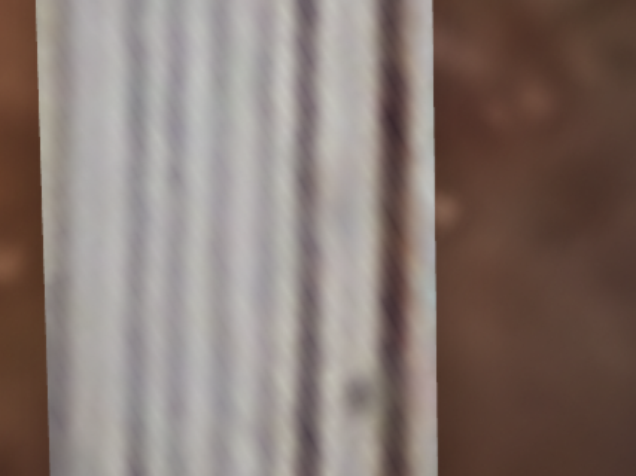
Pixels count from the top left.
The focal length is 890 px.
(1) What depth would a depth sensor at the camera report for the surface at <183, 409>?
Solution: 2.9 inches
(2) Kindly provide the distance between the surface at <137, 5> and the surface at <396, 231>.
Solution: 1.2 inches
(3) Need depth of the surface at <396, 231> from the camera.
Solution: 3.0 inches
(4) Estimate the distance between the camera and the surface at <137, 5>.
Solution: 3.0 inches
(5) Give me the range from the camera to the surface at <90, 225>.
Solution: 2.9 inches
